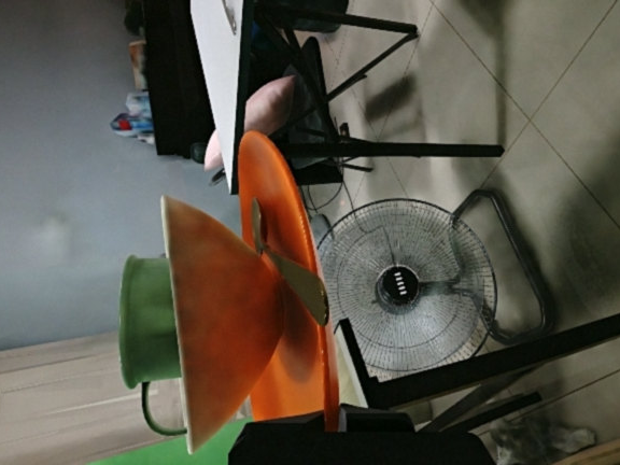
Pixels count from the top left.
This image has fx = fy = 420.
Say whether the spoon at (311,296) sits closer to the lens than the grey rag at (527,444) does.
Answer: yes
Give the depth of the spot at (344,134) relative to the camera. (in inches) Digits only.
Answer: 82.5
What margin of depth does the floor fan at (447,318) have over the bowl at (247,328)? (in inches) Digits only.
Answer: 31.0
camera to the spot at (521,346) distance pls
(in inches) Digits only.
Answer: 17.9
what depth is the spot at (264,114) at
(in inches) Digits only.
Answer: 55.4
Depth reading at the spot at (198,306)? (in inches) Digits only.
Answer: 8.9
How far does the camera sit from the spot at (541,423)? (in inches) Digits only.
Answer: 42.2
